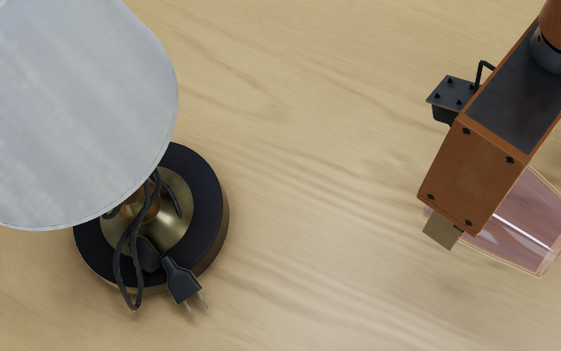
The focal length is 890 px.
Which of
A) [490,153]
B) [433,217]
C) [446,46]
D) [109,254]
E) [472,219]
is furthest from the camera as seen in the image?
[446,46]

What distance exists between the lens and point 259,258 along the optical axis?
2.415 ft

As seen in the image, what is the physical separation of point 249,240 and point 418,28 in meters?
0.241

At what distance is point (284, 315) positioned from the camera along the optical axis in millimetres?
714

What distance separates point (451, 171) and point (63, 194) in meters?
0.221

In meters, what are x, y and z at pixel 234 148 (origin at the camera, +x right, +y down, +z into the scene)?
(-0.040, -0.024, 0.779)

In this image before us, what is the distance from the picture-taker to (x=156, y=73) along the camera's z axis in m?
0.535

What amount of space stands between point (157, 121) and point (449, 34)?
0.345 meters

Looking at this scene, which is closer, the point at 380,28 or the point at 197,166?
the point at 197,166

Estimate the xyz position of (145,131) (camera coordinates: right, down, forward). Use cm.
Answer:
(-7.9, -2.6, 52.6)

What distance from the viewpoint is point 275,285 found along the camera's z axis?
72.5 centimetres

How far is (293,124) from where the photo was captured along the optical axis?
77.7cm

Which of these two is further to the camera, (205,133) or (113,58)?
(205,133)

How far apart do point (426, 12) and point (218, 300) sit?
0.314 m

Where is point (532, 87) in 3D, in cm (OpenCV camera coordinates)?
(13.6, -4.8, 48.2)

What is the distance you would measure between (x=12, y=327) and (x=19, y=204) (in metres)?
0.274

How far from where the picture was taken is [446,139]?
483 millimetres

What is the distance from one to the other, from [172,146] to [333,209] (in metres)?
0.147

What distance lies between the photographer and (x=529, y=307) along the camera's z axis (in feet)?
2.237

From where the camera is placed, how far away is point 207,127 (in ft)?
2.596

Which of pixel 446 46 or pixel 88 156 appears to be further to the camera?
pixel 446 46

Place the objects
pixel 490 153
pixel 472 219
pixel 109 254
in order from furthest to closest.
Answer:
pixel 109 254 > pixel 472 219 > pixel 490 153

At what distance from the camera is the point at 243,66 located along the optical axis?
808 mm
